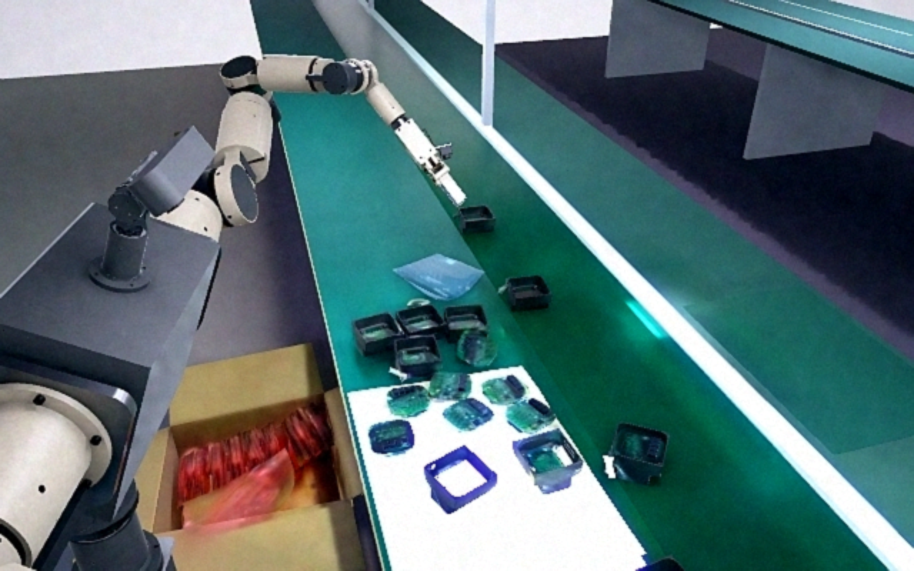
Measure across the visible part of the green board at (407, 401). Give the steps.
Physical size: about 8.0 cm
Edge pixels: (388, 405), (429, 398)
Size in the image = sqrt((429 - 388)^2 + (405 - 398)^2) = 42 px
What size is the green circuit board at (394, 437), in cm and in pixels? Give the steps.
Physical size: about 8.1 cm
Edge pixels: (370, 441), (414, 434)
Size in the image = sqrt((414 - 370)^2 + (441 - 434)^2) = 45 px
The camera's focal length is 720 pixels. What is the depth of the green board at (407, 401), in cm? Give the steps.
Distance from the camera = focal length * physical size / size in the image = 720 * 8.0 / 42 = 137.1 cm
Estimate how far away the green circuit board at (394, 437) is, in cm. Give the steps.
Distance from the camera = focal length * physical size / size in the image = 720 * 8.1 / 45 = 129.6 cm
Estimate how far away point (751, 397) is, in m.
1.399
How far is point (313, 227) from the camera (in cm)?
206.8
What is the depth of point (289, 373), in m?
2.053
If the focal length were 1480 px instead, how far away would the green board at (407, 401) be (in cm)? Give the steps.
Distance from the camera = focal length * physical size / size in the image = 1480 * 8.0 / 42 = 281.9 cm
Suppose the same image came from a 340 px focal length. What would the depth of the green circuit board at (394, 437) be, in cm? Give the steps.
Distance from the camera = focal length * physical size / size in the image = 340 * 8.1 / 45 = 61.2 cm
